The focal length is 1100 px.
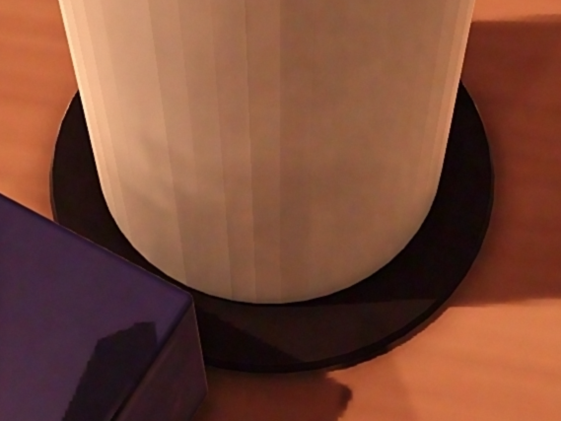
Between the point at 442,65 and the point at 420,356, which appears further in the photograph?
the point at 420,356

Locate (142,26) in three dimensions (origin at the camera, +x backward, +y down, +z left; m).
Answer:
(-0.149, -0.025, 0.019)

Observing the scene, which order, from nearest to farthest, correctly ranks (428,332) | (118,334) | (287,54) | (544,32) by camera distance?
(287,54), (118,334), (428,332), (544,32)

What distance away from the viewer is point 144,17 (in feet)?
0.481

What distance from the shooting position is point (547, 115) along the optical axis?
242 millimetres

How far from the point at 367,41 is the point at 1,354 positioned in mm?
72

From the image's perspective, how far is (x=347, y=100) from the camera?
16.0 centimetres

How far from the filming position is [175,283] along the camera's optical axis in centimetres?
21.8

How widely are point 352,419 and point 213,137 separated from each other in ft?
0.230

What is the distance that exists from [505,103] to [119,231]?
8.9cm

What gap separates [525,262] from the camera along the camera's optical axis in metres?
0.224

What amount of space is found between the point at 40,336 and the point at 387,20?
2.80 inches

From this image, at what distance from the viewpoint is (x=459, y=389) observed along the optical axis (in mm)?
211

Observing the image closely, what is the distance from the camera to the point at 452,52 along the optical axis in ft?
0.564

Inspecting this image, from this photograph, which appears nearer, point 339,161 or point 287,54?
point 287,54

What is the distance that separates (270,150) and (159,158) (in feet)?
0.068

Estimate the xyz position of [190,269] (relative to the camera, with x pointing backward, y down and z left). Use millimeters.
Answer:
(-208, 11, 17)

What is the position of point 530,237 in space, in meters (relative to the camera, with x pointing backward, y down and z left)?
(-0.227, 0.005, -0.052)

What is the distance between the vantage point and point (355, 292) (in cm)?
21.7

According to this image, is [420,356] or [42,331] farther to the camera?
[420,356]

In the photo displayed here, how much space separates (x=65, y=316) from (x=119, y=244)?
53 millimetres

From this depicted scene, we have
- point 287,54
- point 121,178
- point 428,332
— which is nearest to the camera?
point 287,54

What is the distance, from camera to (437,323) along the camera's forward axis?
218mm
